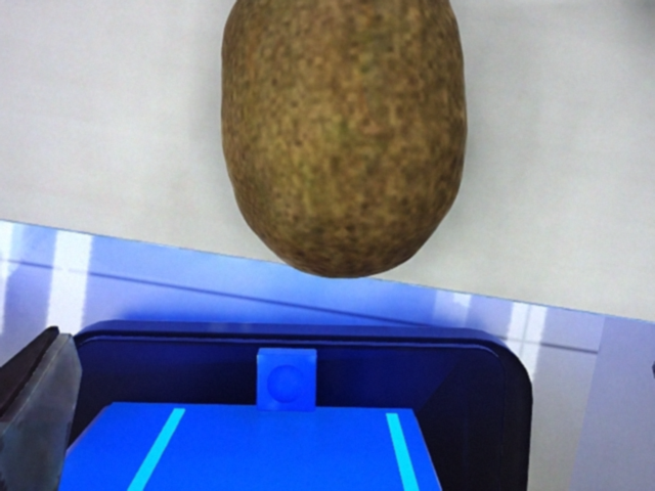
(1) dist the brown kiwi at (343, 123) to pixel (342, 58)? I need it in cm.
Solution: Best guess: 1.2 cm.
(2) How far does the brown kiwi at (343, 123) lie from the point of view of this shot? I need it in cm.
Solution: Looks like 13.2 cm.
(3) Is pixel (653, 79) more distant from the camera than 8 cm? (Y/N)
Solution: Y
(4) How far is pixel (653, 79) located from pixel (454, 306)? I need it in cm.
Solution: approx 78.1 cm
